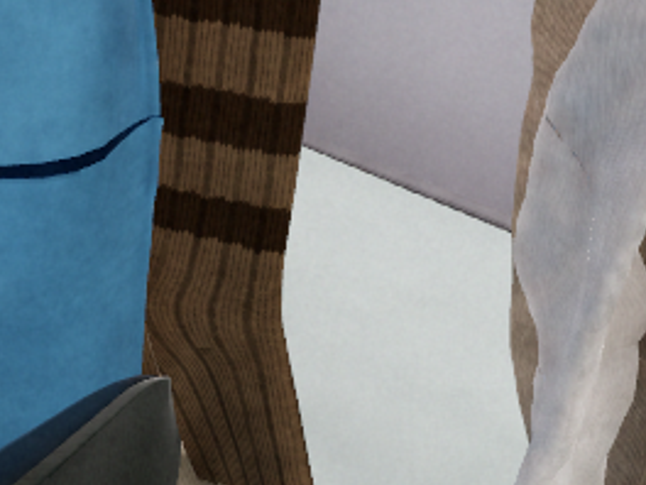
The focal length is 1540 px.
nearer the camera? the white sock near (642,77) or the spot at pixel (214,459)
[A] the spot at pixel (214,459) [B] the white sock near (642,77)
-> [B]
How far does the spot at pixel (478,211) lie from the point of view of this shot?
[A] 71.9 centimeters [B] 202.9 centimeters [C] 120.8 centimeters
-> [A]
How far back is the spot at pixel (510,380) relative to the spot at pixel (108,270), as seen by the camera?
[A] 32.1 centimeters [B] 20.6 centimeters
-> [A]
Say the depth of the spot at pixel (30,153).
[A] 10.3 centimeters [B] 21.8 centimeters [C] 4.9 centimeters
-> [B]
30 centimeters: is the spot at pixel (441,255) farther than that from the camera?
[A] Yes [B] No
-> [A]
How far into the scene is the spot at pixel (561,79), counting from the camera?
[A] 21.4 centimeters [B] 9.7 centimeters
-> [A]
